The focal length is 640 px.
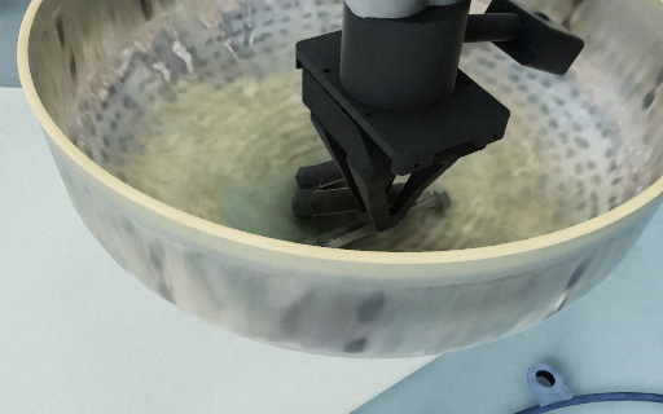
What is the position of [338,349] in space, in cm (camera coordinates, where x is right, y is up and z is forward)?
(0.3, -5.6, 25.1)

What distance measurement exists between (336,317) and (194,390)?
13.2 centimetres

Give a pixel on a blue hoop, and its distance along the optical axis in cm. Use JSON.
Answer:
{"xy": [554, 393], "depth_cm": 33.4}

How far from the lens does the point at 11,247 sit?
1.277ft

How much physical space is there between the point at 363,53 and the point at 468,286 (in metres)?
0.118

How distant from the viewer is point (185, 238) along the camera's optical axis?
0.222 meters

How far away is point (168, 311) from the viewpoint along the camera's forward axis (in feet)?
1.189

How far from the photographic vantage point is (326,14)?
481 millimetres

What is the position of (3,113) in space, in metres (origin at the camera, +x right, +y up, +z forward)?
(-0.246, 0.070, 0.479)

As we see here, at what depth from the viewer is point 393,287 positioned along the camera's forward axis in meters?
0.218

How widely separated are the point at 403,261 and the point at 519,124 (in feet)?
0.836

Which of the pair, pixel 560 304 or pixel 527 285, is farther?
pixel 560 304

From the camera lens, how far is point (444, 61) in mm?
283

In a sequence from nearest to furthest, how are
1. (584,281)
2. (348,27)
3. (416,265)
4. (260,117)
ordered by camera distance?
(416,265) < (584,281) < (348,27) < (260,117)

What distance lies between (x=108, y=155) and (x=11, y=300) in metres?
0.099

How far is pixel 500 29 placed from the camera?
1.055 ft

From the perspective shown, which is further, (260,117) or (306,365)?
(260,117)

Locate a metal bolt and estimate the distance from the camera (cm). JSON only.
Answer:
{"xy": [440, 197], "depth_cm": 39.7}

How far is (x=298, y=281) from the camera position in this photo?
0.720ft
